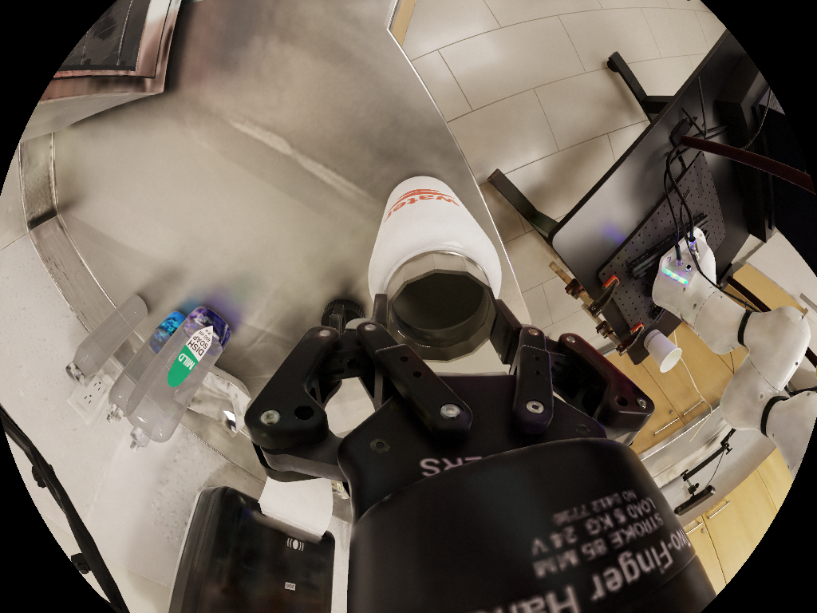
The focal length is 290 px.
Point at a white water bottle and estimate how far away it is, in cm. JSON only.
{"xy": [428, 223], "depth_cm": 16.4}
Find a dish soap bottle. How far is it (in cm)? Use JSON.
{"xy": [174, 374], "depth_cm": 30.9}
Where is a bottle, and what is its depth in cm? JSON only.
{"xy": [136, 311], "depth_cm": 39.0}
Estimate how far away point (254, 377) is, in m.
0.526
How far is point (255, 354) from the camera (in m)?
0.492
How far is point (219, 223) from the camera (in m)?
0.355
